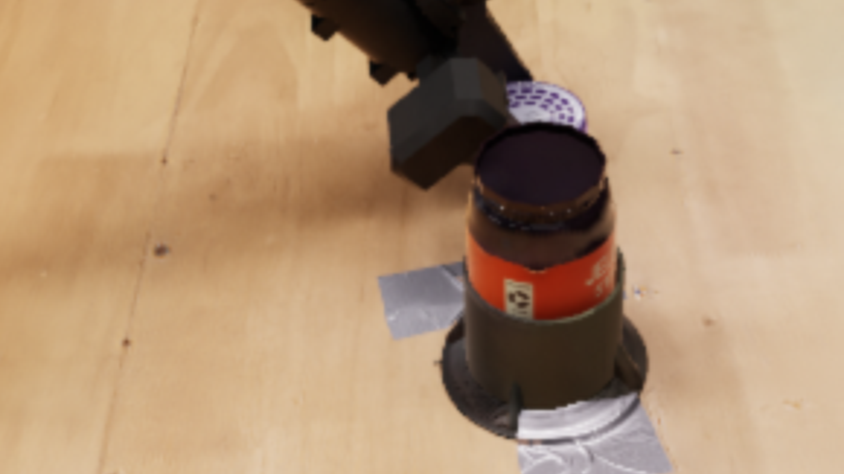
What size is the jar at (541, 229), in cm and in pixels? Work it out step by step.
Physical span ≈ 9.4 cm
Edge pixels: (541, 119), (541, 319)
Span in the image = 319 − 119 = 200 px
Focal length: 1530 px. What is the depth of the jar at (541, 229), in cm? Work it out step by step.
Depth = focal length × physical span / span in the image = 1530 × 9.4 / 200 = 71.9 cm
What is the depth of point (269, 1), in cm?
103.3
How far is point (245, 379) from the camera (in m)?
0.776
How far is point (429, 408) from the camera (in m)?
0.759
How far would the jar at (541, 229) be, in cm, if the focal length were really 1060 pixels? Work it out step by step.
Depth = focal length × physical span / span in the image = 1060 × 9.4 / 200 = 49.8 cm
